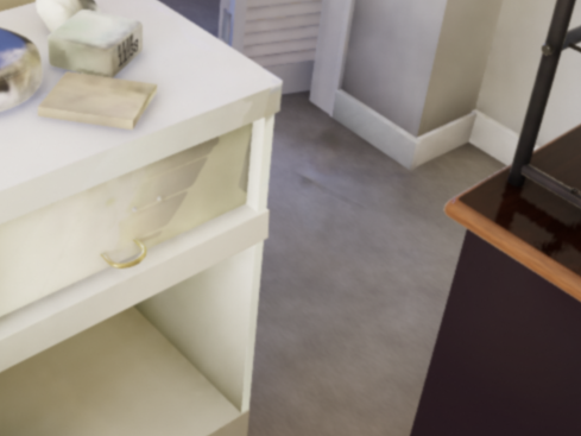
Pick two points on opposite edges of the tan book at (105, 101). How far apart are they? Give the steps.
True span ≈ 11.3 cm
Opposite edges: (48, 93), (145, 107)
Span in the image = √((145 − 48)² + (107 − 93)²) = 98 px
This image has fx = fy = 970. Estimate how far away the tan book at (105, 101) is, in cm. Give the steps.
Depth = focal length × true span ÷ span in the image = 970 × 11.3 ÷ 98 = 111.8 cm
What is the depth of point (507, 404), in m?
0.924
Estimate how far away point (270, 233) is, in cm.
202.8
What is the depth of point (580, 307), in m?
0.816
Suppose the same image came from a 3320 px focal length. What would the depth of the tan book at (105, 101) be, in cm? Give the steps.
Depth = focal length × true span ÷ span in the image = 3320 × 11.3 ÷ 98 = 382.8 cm
